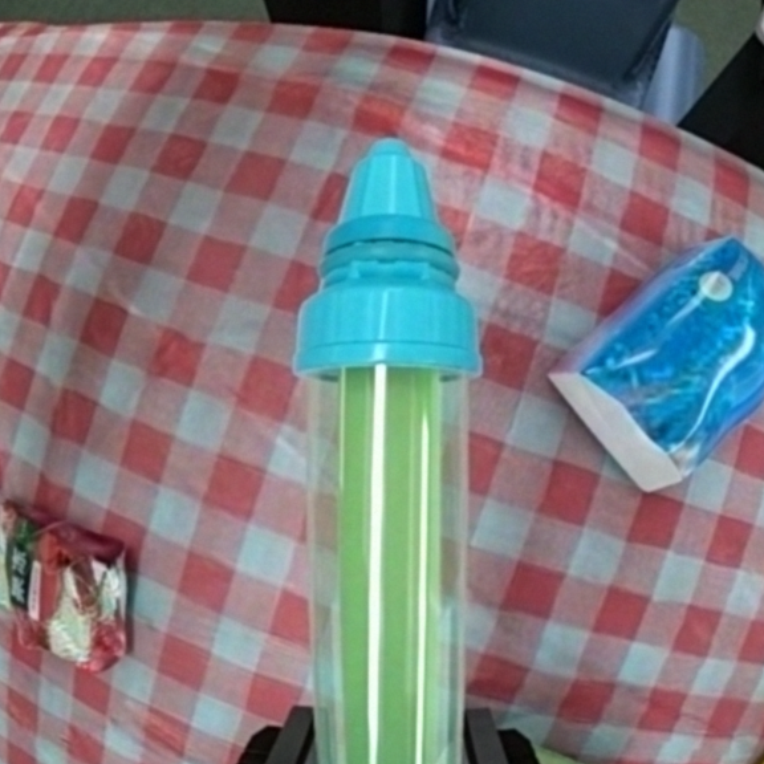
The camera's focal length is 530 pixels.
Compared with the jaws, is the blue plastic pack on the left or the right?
Right for the blue plastic pack.
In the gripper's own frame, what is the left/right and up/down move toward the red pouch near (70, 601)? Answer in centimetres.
Shift 19.5 cm to the left and 3.6 cm down.
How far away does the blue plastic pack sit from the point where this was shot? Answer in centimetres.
Somewhere near 23.1 cm.
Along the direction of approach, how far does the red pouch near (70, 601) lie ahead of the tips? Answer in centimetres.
16.4 cm in the pointing direction.
